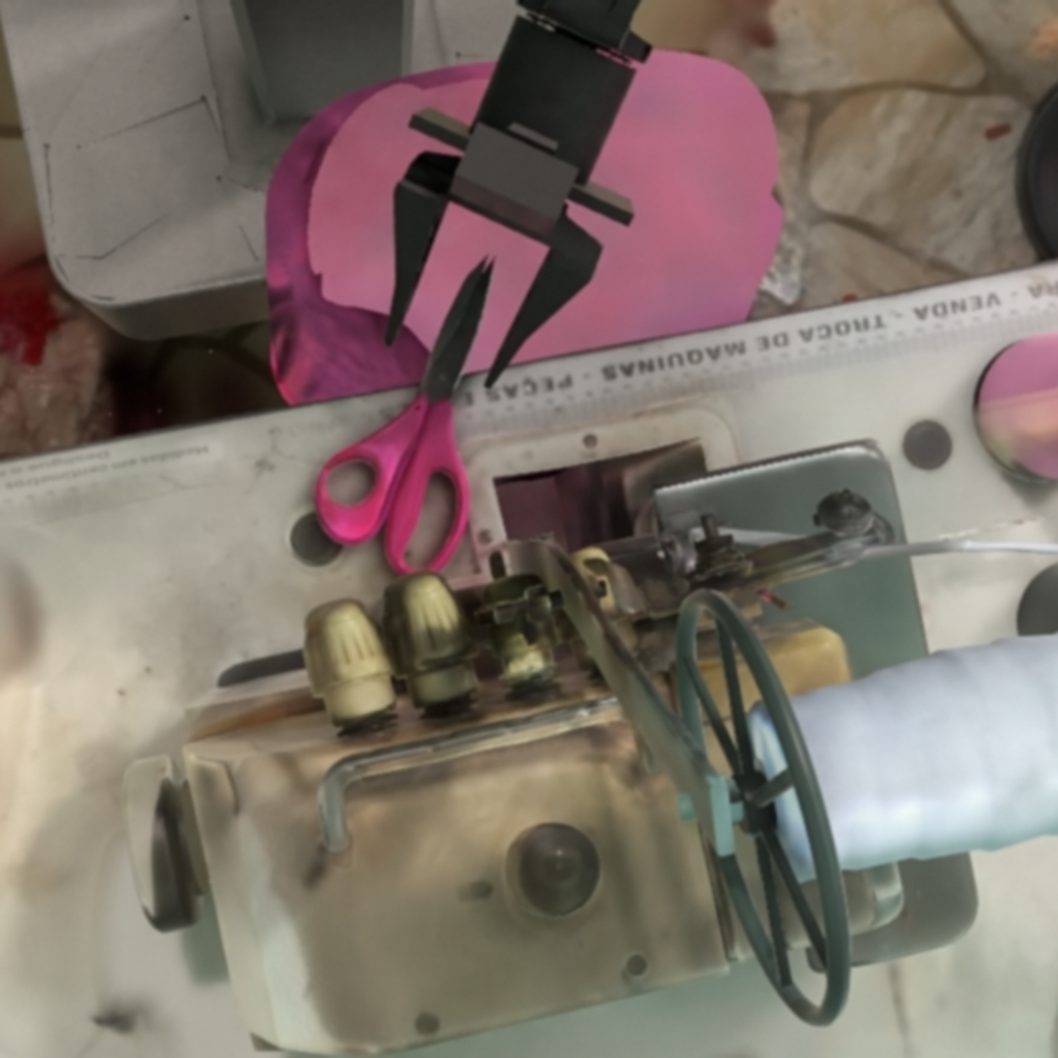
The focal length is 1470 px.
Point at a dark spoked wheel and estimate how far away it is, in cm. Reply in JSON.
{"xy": [824, 863], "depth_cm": 30.8}
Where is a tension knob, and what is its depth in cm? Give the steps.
Pixel: (438, 671)
Opposite edges: (409, 573), (447, 699)
Apparent span = √((447 − 409)² + (699 − 573)²) = 132 px
Real span ≈ 4.6 cm
Depth = focal length × real span / apparent span = 1470 × 4.6 / 132 = 51.2 cm
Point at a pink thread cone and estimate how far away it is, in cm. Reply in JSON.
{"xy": [1037, 437], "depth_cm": 67.2}
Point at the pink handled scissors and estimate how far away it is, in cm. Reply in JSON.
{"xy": [432, 427], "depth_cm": 69.2}
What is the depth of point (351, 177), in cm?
80.3
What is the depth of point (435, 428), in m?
0.692
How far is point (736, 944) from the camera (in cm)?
50.3
